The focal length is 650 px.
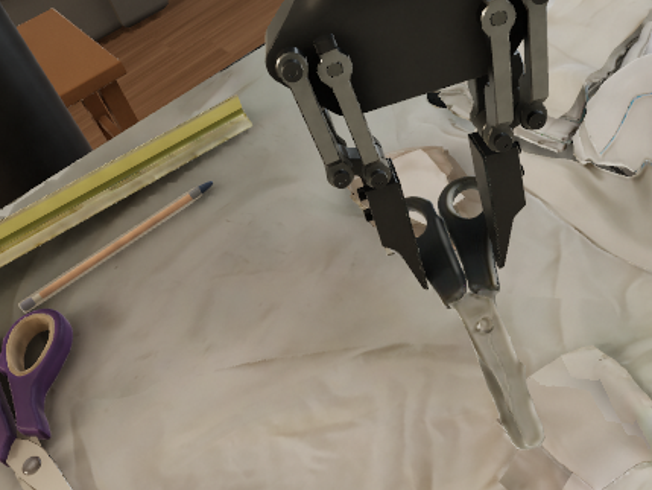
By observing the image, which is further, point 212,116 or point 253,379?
point 212,116

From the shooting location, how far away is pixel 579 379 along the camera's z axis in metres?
0.29

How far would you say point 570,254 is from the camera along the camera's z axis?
34.7 centimetres

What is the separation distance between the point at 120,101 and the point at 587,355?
1.11 meters

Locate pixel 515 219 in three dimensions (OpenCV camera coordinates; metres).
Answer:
(0.108, -0.014, 0.371)

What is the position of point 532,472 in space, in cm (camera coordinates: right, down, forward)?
(8.6, 9.5, 27.1)

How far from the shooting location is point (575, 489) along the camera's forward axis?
25.5 cm

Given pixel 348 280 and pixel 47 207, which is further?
pixel 47 207

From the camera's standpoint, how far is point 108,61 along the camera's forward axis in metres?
1.18

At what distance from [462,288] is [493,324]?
2.1 cm

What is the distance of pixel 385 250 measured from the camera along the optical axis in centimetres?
37.6

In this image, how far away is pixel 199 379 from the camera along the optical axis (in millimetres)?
347

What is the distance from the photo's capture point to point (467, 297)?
262 millimetres

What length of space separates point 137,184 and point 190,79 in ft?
5.20

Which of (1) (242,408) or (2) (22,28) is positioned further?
(2) (22,28)

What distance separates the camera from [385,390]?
31.9 centimetres

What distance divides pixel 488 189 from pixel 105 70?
106.7cm

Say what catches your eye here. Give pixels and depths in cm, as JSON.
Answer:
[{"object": "small black handled scissors", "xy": [461, 230], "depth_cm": 28.2}, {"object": "cut cloth", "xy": [602, 402], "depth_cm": 27.7}, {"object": "purple handled scissors", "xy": [34, 480], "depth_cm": 31.9}]
